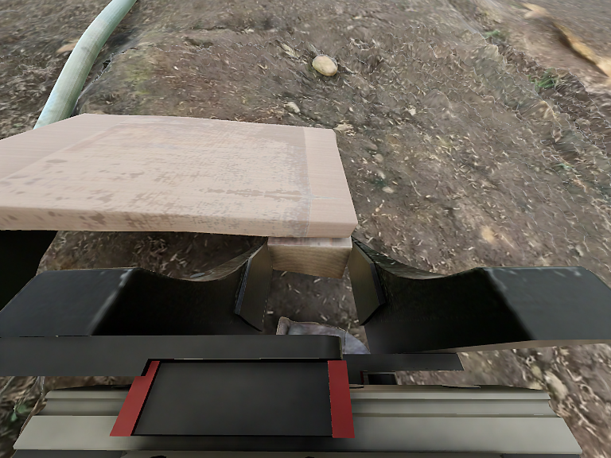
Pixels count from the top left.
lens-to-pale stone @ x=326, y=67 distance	364 mm
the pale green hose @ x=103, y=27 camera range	359 mm
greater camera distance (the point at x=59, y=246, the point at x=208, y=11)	The point at x=208, y=11
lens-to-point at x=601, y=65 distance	531 mm
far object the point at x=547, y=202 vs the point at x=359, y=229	The point at x=547, y=202
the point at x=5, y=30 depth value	414 mm
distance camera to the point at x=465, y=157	312 mm
